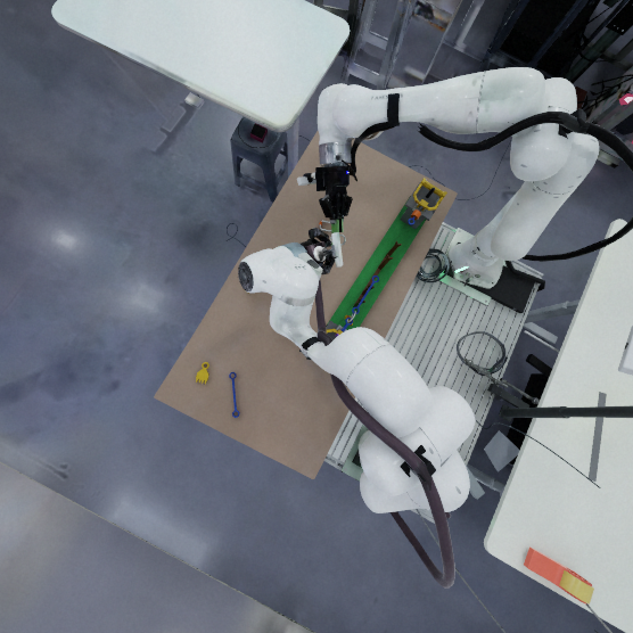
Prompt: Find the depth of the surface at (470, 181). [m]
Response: 2.24 m.

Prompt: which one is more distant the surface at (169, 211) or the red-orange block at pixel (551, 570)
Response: The surface at (169, 211).

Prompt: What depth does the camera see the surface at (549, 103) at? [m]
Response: 0.63 m.

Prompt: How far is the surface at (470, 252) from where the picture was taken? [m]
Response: 1.15 m.

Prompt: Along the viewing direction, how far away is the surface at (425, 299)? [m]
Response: 1.28 m.

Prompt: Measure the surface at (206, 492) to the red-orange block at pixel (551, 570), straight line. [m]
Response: 1.58 m.

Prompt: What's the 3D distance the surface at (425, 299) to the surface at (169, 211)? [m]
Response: 1.70 m.

